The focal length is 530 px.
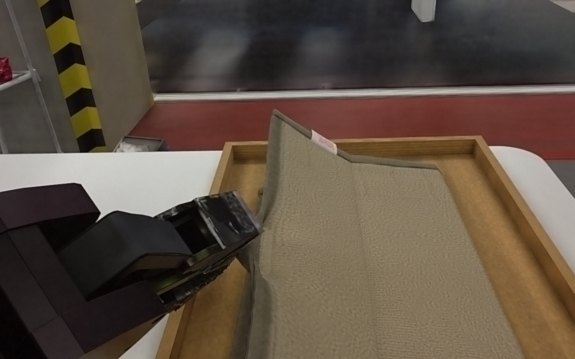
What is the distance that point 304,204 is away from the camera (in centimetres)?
36.5

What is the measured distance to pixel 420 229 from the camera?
0.394 metres

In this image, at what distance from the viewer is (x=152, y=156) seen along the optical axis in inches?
22.95

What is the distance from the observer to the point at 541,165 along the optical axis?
0.525 meters

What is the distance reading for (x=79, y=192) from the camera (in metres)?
0.178

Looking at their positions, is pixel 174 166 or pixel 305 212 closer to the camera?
pixel 305 212

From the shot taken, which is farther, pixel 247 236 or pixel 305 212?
pixel 305 212

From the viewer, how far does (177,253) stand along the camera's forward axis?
0.200 m

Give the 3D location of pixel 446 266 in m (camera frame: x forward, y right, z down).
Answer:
(0.356, 0.107, 0.059)

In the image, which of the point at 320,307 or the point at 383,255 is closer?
the point at 320,307

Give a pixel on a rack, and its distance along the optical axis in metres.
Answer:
[2,143], 1.896 metres

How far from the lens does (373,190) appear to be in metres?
0.437

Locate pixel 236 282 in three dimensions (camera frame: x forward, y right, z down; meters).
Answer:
(0.379, -0.036, 0.074)

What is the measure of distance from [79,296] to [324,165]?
30.3cm

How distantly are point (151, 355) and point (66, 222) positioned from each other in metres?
0.191

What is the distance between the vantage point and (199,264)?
0.223 metres

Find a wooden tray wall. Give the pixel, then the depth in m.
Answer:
[542, 247], 0.374 m

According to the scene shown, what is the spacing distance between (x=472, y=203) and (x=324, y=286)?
21.0 cm

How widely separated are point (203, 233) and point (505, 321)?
0.647 ft
